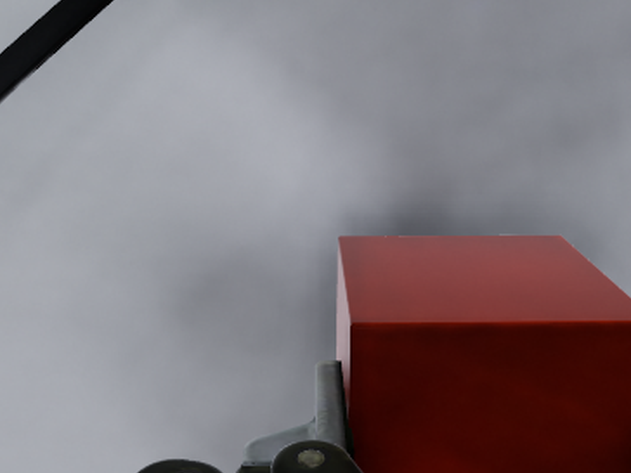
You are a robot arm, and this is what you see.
Need the farther of pixel x=106, y=451 and pixel x=500, y=423 from the camera.
=> pixel x=106, y=451
How distant is pixel x=224, y=201 from pixel x=513, y=414?
=> approx. 9.4 centimeters
Can you tell how far pixel x=479, y=472 is from the camera?
=> approx. 13.6 centimeters
Distance of pixel x=224, y=201 from the lens?
=> approx. 19.8 centimeters
Pixel x=513, y=414 is how far from the camera?
=> approx. 13.3 centimeters
Find the depth of pixel x=416, y=61.
=> approx. 19.0 centimeters
how far apart pixel x=106, y=451 and pixel x=416, y=61
=> approx. 13.1 centimeters
